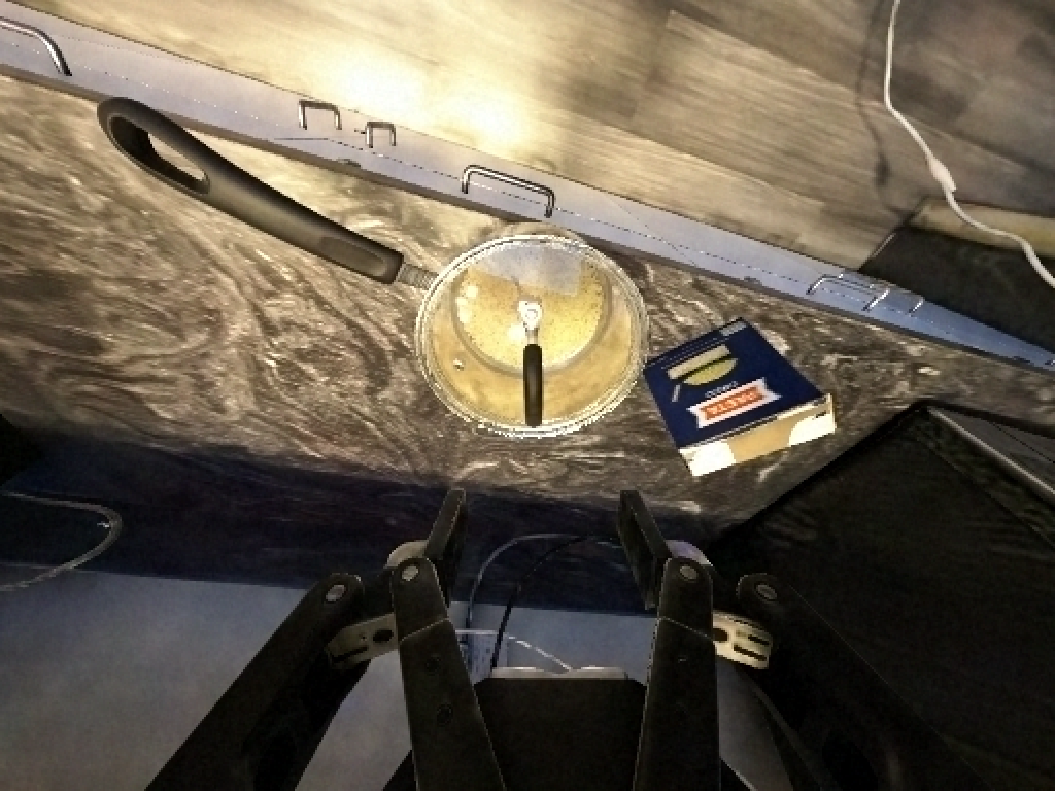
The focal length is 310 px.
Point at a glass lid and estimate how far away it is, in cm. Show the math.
Position in the image: (499, 322)
Endpoints: (422, 336), (642, 336)
Apparent size = 642 - 422 = 220 px
Real size ≈ 16.1 cm
Distance from the camera = focal length × real size / apparent size = 310 × 16.1 / 220 = 22.7 cm
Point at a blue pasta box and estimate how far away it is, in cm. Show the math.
Position in the image: (691, 386)
Endpoints: (713, 331), (768, 453)
Apparent size = √((768 - 713)² + (453 - 331)²) = 134 px
Real size ≈ 13.4 cm
Distance from the camera = focal length × real size / apparent size = 310 × 13.4 / 134 = 31.0 cm
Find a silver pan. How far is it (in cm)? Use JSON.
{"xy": [213, 188], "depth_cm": 15.0}
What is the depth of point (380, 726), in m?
0.440
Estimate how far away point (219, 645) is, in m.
0.459
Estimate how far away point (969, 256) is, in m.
0.873
